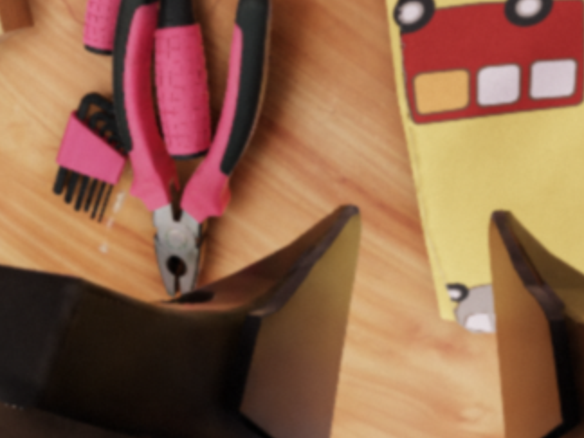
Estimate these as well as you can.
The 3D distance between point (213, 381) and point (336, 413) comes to 10.2 inches.
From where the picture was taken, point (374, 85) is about 8.3 inches away.
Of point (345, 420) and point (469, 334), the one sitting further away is point (345, 420).
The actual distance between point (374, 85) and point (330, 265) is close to 4.7 inches.
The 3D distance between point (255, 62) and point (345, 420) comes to 8.7 inches.
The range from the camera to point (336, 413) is 12.0 inches.
